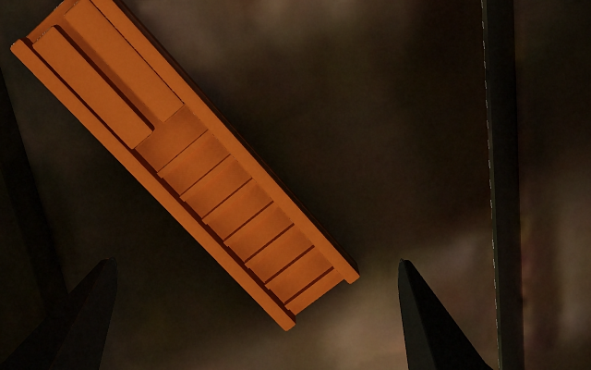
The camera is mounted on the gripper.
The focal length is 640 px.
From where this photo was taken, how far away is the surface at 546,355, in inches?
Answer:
5.4 in from the camera.
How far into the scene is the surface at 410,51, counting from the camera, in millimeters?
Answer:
About 114 mm from the camera.
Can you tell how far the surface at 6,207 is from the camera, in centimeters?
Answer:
Roughly 12.2 cm.
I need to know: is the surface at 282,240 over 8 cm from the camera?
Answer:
yes
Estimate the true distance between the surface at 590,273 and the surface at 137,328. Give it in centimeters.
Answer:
Around 9.3 cm.
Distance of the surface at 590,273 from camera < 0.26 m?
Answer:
yes
